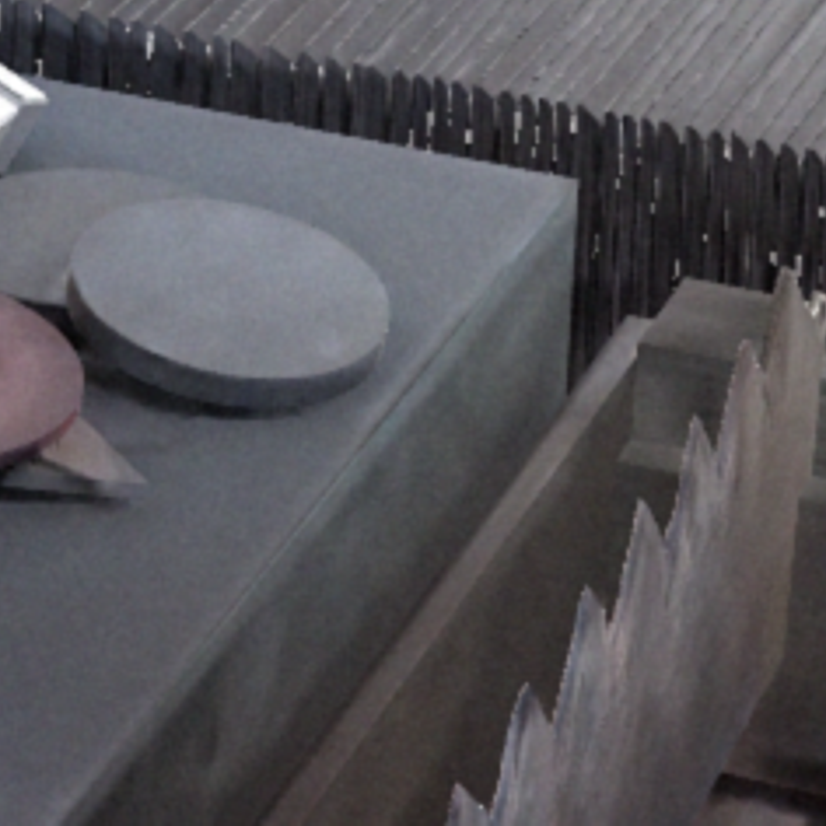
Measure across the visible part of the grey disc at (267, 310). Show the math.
True size ≈ 7.3 cm
Opposite edges: (70, 272), (384, 334)
Size in the image = √((384 - 70)² + (334 - 272)²) = 320 px
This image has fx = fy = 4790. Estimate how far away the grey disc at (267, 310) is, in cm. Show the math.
Distance = focal length · true size / size in the image = 4790 · 7.3 / 320 = 109.3 cm
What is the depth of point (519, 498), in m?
1.11
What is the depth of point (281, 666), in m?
1.04
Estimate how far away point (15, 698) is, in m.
0.97
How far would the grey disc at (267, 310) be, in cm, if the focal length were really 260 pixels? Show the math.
Distance = focal length · true size / size in the image = 260 · 7.3 / 320 = 5.9 cm
